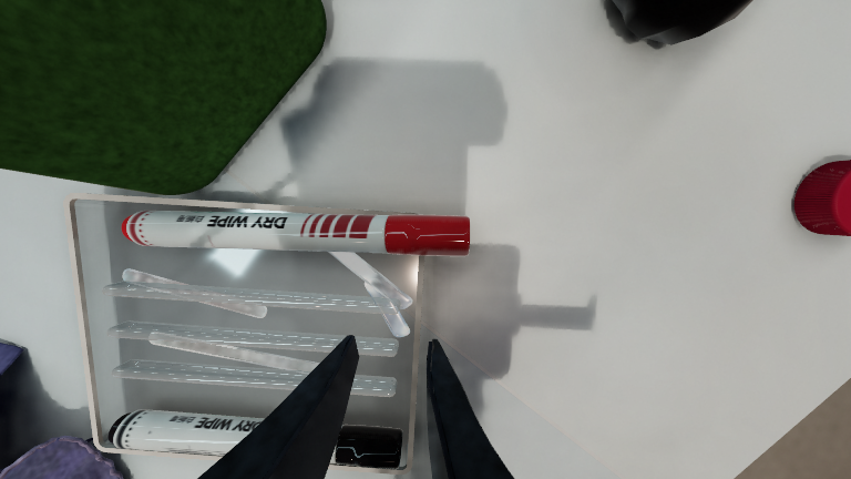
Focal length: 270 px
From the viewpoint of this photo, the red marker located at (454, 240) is 92 millimeters away.
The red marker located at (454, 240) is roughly 14 millimeters across.
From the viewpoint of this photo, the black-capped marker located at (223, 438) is 122 millimeters away.
